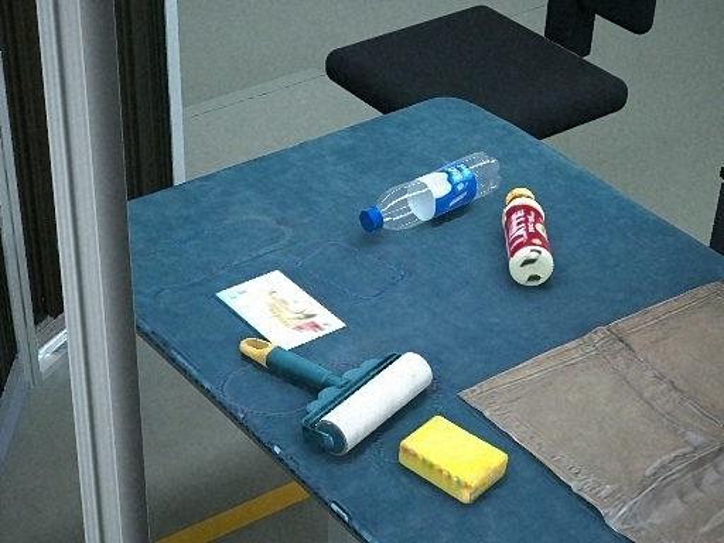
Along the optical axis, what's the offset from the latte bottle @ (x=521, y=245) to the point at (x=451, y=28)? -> I'd say 1.11 metres.
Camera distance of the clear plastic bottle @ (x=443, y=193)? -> The camera is 2.07 metres from the clear plastic bottle @ (x=443, y=193).
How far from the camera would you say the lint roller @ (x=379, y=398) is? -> About 1.72 metres from the camera.
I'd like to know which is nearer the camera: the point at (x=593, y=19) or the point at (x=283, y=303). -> Should be the point at (x=283, y=303).
